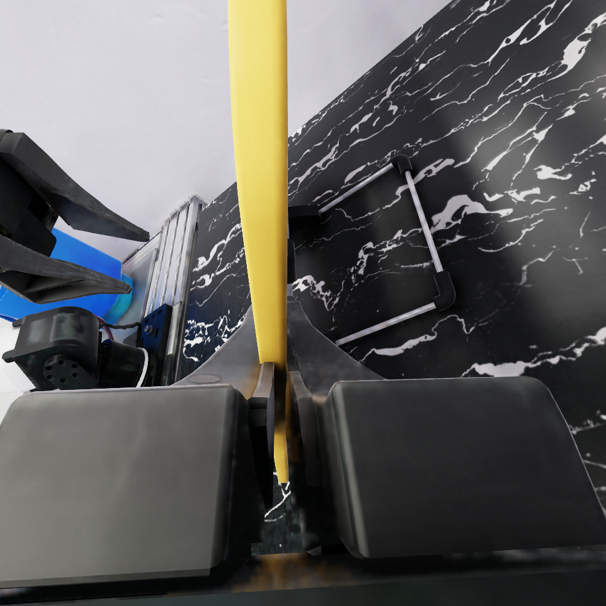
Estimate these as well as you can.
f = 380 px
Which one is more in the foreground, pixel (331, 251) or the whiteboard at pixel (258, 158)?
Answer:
whiteboard at pixel (258, 158)
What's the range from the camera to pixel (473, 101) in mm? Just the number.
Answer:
314
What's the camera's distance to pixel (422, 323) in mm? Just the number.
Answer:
272
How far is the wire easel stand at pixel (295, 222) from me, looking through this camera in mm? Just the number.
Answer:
387
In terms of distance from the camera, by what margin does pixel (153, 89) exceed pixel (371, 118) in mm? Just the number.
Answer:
94
